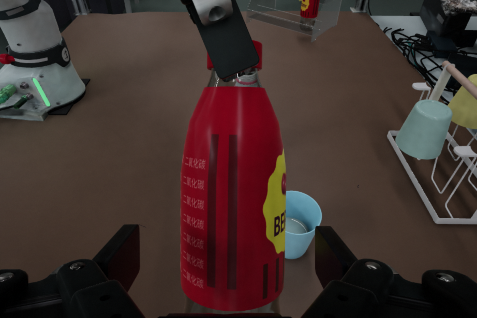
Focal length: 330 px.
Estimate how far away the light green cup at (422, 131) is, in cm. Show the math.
Physical size ≈ 10.3 cm
Endpoints: (414, 157), (433, 100)
Size in the image = √((433 - 414)² + (157 - 100)²) = 60 px
Depth = focal length × physical size / size in the image = 330 × 10.3 / 60 = 56.7 cm
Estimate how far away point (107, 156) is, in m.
0.682
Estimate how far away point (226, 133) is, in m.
0.155
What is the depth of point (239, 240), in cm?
15.3
